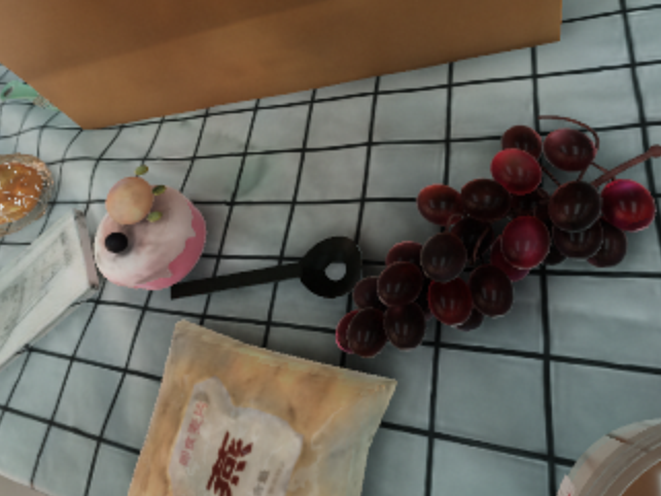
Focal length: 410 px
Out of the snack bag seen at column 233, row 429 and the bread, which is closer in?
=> The snack bag.
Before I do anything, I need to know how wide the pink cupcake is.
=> Approx. 0.064 metres.
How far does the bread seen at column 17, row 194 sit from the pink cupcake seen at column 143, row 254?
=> Approx. 0.176 metres.
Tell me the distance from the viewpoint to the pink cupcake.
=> Approx. 0.241 metres.
